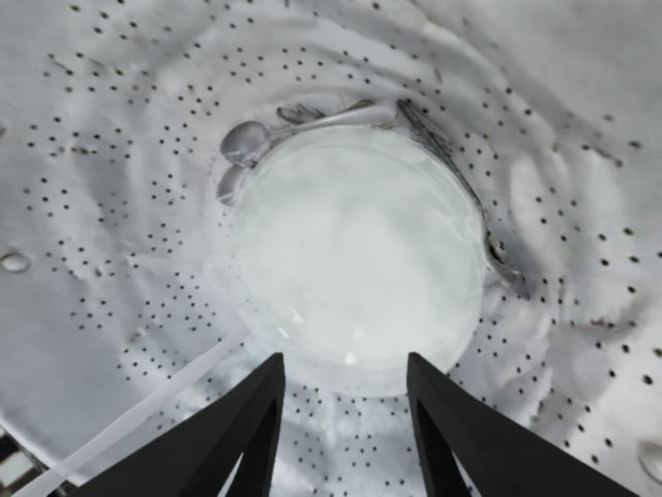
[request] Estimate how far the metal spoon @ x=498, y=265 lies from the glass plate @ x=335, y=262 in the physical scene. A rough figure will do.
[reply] approx 0.13 m
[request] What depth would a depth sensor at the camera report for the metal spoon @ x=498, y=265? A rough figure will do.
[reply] The depth is 0.22 m.
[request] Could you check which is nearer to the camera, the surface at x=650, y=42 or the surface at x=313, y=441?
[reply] The nearer one is the surface at x=650, y=42.
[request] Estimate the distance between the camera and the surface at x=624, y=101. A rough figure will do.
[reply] Approximately 0.11 m.
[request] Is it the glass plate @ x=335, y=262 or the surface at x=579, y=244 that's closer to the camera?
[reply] The surface at x=579, y=244 is nearer the lens.
